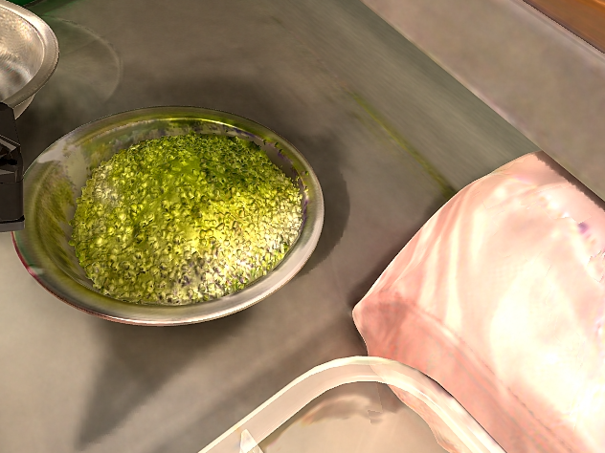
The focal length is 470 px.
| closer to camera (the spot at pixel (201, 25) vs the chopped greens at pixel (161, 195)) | the chopped greens at pixel (161, 195) |
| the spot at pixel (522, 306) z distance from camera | 0.211 metres |
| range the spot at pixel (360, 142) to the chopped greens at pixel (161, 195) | 0.211 metres |
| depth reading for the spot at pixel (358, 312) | 0.302 metres |
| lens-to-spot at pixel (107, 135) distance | 0.343 metres |
